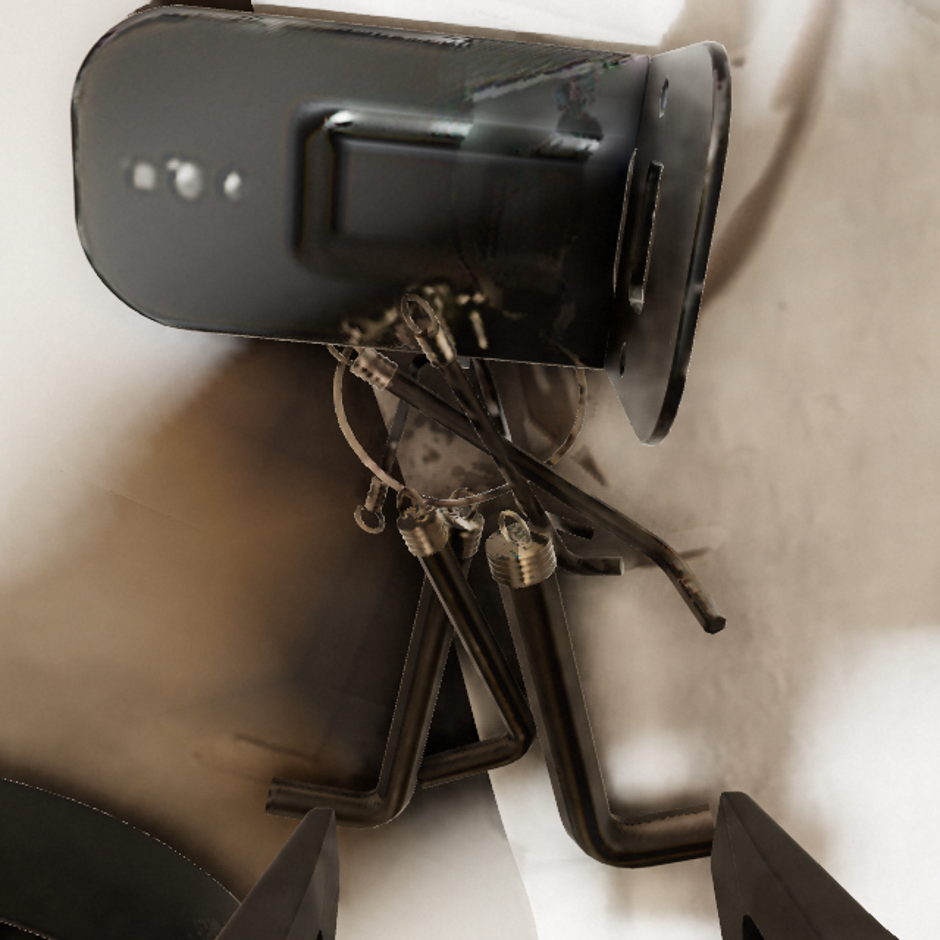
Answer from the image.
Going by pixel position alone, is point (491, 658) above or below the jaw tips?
above
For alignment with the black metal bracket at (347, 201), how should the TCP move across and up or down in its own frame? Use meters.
0.025m left / 0.075m up
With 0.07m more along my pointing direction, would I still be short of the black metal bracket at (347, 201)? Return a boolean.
false
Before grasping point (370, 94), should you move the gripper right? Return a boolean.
false
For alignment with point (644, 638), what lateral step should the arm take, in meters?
0.023m right
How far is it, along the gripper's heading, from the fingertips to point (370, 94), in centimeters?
about 4.1cm
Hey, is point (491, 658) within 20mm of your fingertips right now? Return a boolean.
false
